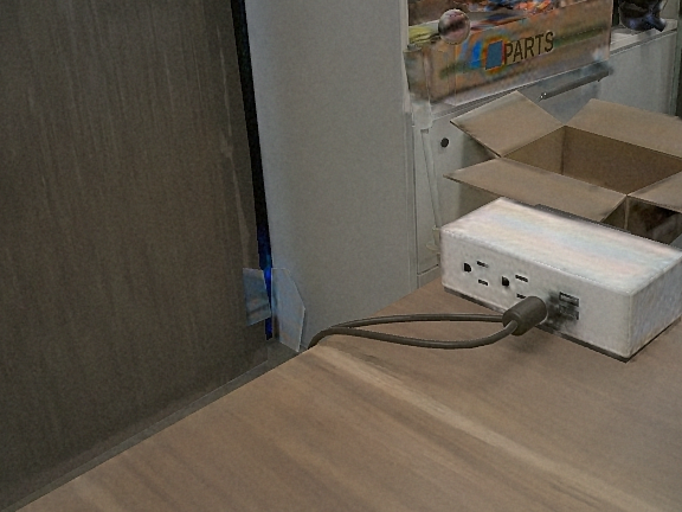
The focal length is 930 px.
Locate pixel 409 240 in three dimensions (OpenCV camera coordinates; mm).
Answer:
(131, -31, 1789)

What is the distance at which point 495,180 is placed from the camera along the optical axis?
1.312 meters

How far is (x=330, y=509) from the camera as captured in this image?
44.3 cm

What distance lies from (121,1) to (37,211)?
40.0cm

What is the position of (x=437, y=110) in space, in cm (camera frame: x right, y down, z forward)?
(18.1, -27.1, 173.5)

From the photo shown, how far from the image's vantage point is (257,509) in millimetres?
447

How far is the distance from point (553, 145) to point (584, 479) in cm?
113.9

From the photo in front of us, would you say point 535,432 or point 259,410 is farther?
point 259,410

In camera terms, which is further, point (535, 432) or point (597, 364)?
point (597, 364)

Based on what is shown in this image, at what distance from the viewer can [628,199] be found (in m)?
1.266

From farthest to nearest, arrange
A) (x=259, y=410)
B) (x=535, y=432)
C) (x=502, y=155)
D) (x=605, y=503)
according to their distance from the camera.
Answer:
1. (x=502, y=155)
2. (x=259, y=410)
3. (x=535, y=432)
4. (x=605, y=503)

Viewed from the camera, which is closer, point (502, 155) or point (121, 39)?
point (502, 155)

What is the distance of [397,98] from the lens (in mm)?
1677

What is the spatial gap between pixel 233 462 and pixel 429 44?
1.345m

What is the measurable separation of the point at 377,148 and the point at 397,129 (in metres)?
0.075

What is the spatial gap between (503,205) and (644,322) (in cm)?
13.9

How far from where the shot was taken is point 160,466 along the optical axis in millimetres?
481

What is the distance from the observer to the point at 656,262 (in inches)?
21.44

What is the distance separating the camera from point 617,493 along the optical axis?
439mm

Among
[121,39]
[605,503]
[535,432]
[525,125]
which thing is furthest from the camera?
[121,39]

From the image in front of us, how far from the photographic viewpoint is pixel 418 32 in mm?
1666

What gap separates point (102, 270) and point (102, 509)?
136.9 cm

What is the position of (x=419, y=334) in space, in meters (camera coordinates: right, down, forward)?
(0.049, 0.049, 0.578)
